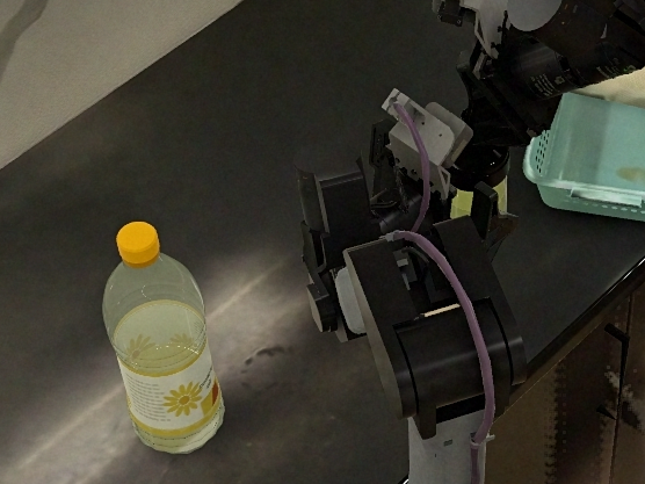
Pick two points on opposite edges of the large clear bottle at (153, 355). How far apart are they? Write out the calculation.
Physical span ≈ 7.9 cm
Opposite edges: (118, 363), (208, 345)
Apparent span = √((208 − 118)² + (363 − 345)²) = 92 px
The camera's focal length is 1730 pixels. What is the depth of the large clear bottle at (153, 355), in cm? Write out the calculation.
Depth = focal length × physical span / apparent span = 1730 × 7.9 / 92 = 148.6 cm
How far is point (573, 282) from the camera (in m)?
1.72
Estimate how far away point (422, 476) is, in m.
1.27
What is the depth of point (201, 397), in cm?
154.2
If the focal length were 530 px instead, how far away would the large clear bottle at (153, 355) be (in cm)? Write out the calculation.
Depth = focal length × physical span / apparent span = 530 × 7.9 / 92 = 45.5 cm
